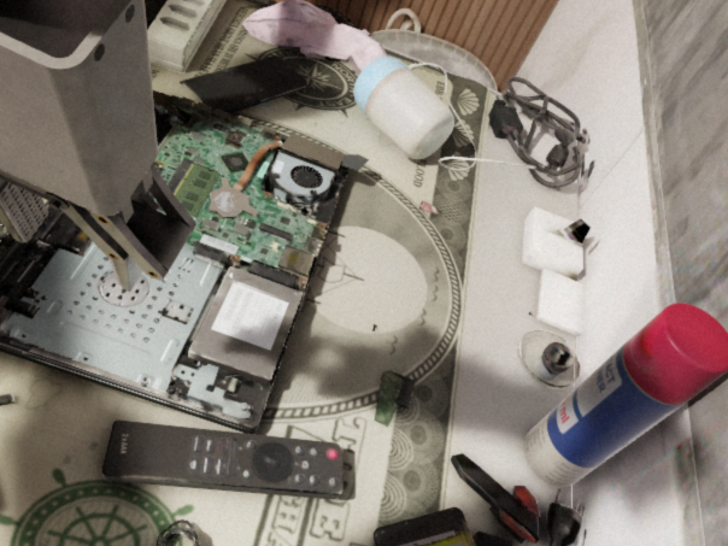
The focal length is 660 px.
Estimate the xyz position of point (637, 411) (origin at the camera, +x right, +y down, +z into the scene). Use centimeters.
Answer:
(19.9, 10.1, 47.7)

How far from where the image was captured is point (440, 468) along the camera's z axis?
0.556m

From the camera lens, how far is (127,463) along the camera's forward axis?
46.6 cm

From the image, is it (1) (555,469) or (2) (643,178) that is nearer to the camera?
(1) (555,469)

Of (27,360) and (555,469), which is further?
(555,469)

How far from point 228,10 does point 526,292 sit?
1.793ft

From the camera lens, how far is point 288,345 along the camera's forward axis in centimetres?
58.9

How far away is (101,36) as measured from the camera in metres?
0.186

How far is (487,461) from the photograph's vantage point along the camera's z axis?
0.575 metres

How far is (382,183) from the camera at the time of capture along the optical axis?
76.5 centimetres

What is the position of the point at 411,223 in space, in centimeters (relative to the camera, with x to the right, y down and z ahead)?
(5.3, -5.5, 73.7)

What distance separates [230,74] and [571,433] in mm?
566

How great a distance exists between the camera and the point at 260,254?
61.6cm

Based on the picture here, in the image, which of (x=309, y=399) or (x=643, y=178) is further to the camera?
(x=643, y=178)

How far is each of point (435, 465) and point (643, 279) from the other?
26.3 centimetres

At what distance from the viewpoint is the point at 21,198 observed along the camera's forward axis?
341mm

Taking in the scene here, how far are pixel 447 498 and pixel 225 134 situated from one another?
1.413ft
